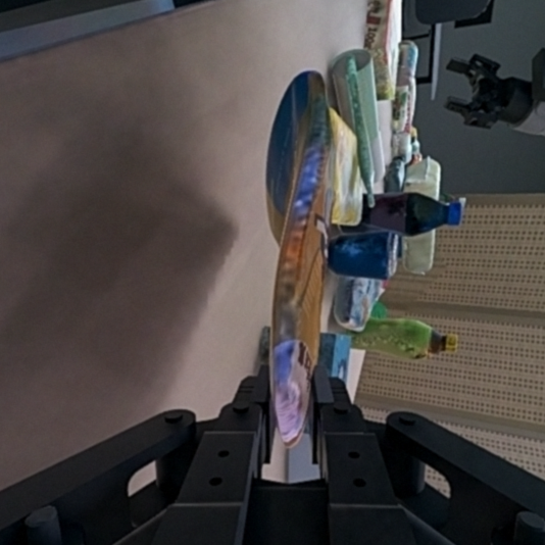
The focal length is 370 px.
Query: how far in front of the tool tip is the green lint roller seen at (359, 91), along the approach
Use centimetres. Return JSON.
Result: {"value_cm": 35.1}
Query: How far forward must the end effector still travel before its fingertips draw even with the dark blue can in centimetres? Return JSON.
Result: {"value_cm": 34.4}
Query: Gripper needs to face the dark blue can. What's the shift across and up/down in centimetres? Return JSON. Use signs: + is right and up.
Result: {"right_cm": 8.9, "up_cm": 4.0}
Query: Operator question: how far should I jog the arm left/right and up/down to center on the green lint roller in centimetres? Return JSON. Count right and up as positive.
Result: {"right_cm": 7.5, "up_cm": 22.6}
